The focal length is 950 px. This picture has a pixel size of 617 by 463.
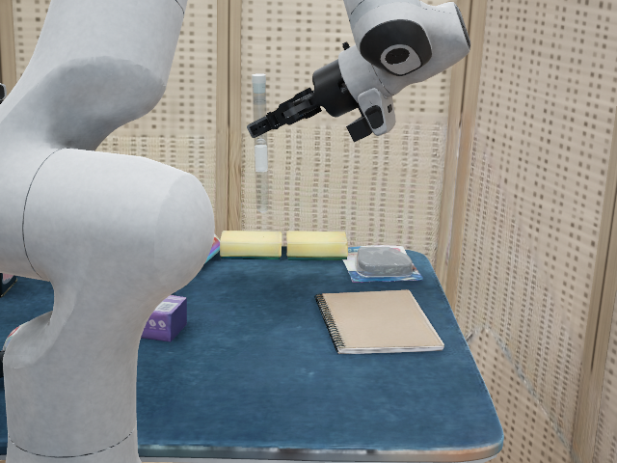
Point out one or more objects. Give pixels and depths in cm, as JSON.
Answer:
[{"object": "clear tube", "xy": [262, 160], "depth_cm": 142.7}, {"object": "yellow sponge", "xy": [316, 248], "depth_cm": 168.2}, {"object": "brown spiral notebook", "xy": [387, 313], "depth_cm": 144.9}]

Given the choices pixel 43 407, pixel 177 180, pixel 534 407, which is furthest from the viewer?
pixel 534 407

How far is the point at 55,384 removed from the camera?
0.762 m

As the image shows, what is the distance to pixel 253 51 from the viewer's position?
200.4 cm

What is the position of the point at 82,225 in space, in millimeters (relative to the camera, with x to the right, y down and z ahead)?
(-169, -5, 708)

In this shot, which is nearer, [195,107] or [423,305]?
[423,305]

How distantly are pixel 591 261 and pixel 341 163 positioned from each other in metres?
0.614

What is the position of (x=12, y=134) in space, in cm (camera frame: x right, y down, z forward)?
(-23.4, -7.6, 74.8)

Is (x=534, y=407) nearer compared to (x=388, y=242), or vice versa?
(x=534, y=407)

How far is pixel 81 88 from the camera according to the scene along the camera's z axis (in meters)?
0.757

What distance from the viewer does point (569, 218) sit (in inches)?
67.18

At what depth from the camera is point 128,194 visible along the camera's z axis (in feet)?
2.320

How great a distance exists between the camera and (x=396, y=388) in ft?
4.057

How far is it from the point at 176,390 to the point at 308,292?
1.270 feet

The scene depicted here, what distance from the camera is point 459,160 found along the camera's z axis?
2021 millimetres

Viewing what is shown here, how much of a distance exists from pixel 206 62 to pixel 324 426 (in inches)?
43.53

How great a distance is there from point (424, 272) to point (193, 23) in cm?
76.8

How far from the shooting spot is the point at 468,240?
2033mm
